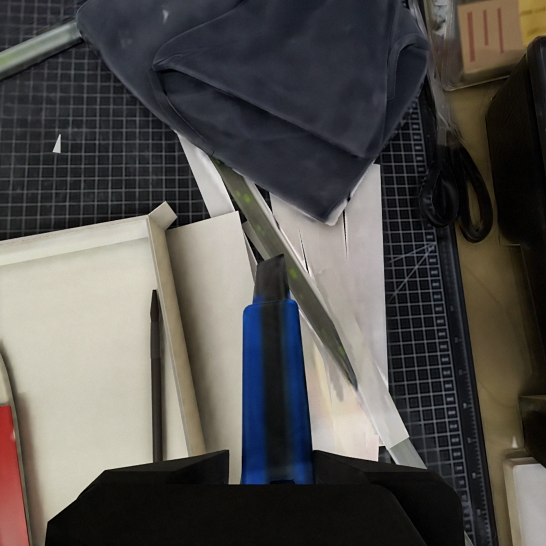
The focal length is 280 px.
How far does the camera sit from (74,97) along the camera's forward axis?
222 mm

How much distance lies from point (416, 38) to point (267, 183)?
17.9 centimetres

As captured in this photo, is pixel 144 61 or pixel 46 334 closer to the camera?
pixel 46 334

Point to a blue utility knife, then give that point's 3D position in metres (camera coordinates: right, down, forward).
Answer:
[285, 440], at (0.005, 0.073, 0.122)

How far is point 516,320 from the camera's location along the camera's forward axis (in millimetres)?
236

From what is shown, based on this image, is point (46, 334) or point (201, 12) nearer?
point (46, 334)

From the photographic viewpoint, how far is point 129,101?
0.226 m

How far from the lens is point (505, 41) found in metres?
0.244

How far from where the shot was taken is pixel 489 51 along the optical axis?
24.3 cm

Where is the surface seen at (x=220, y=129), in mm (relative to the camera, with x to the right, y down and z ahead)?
(-41, -112, 217)

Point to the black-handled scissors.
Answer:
(437, 105)

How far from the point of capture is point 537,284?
0.682 feet

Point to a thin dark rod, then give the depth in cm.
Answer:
(158,452), 18.6 cm

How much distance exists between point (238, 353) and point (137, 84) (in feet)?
0.725

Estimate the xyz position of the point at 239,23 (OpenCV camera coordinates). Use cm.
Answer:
(-2.6, -19.1, 21.4)

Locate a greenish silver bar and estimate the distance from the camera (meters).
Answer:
(47, 49), 0.223 meters

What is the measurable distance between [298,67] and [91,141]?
0.555 feet

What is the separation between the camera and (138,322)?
20.2 cm

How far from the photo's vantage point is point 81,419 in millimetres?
191

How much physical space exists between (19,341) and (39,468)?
85mm
